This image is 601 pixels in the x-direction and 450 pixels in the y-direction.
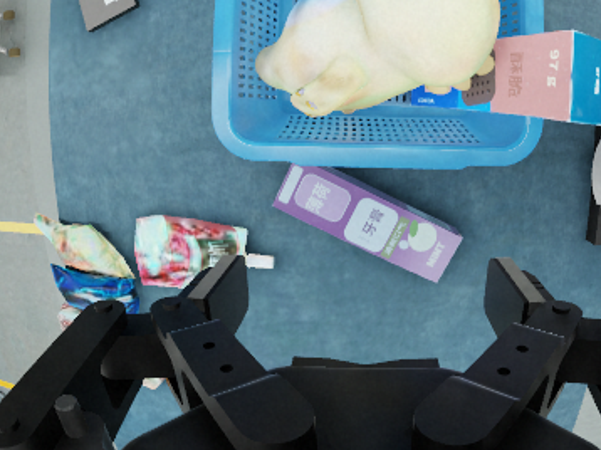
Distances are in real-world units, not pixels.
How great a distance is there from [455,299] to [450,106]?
237 millimetres

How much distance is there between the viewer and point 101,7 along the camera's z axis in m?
0.404

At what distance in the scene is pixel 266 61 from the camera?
1.085 feet

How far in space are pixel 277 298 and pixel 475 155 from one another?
0.903 feet

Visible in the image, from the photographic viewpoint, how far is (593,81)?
0.192m

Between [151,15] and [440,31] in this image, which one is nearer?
[440,31]

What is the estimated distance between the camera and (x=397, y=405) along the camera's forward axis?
71 mm

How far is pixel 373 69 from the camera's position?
0.901 feet

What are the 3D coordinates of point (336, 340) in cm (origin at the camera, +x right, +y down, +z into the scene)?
(4.0, 13.6, 48.9)

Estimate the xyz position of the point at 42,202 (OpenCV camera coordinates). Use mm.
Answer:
(-930, -54, 1345)

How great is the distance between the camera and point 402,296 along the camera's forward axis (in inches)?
18.25

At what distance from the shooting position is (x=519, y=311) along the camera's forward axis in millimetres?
105

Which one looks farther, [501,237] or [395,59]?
[501,237]

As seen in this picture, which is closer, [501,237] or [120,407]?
[120,407]

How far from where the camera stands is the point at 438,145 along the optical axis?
1.025 feet

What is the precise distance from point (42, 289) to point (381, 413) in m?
1.735

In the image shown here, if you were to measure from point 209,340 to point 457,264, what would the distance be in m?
0.408
